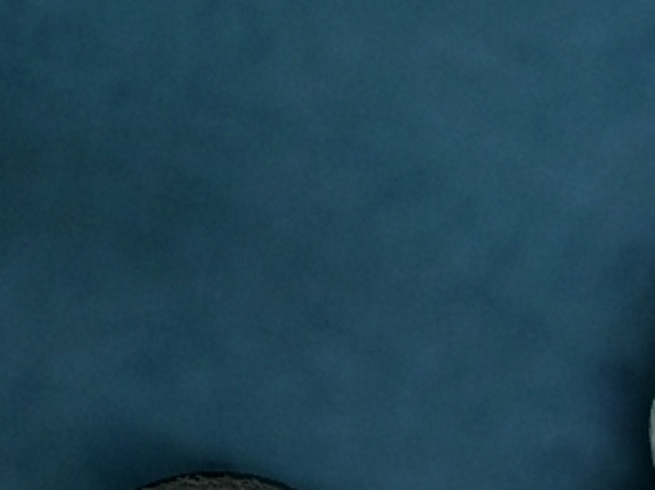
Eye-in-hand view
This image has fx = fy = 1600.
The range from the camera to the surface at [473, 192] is 36.2 centimetres.
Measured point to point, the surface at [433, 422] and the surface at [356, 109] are 7.6 centimetres apart.
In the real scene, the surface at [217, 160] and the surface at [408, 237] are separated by 4.7 centimetres, point to point.
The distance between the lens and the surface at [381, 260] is 36.4 centimetres.
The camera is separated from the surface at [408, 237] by 36.3 centimetres.
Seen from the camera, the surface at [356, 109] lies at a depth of 35.6 centimetres.
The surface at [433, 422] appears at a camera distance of 37.3 centimetres.
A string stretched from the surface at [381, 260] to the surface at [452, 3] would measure 6.0 centimetres.
